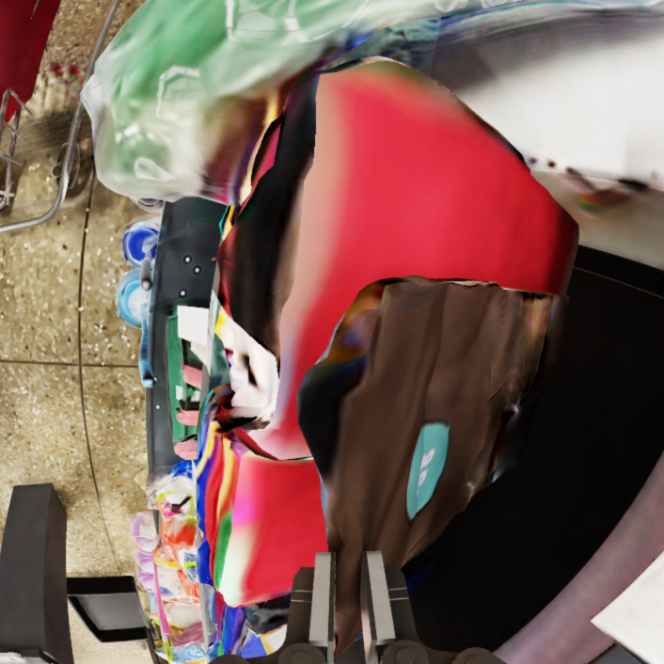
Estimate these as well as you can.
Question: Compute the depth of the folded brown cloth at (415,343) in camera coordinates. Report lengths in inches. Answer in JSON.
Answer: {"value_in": 5.4}

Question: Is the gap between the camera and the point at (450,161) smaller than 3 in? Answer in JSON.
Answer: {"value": false}

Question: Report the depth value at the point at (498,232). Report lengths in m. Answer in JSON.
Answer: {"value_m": 0.218}

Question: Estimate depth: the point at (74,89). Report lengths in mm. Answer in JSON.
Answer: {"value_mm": 446}

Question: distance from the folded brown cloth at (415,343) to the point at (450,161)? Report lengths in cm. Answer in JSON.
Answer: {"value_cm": 11.4}

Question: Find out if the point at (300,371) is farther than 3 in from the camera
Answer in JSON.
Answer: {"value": true}

